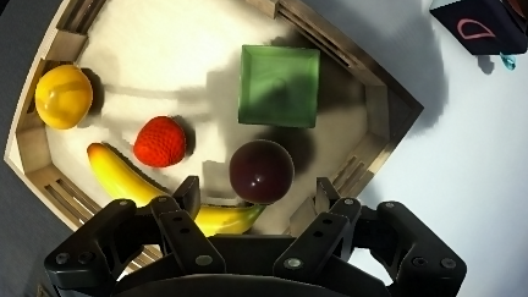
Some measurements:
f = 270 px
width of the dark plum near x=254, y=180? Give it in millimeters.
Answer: 52 mm
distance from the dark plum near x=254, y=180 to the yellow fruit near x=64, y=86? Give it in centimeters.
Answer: 18.1 cm
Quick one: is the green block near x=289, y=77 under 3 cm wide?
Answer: no
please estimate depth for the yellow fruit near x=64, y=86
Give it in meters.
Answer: 0.185 m
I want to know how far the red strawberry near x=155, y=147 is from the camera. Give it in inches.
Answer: 7.9 in
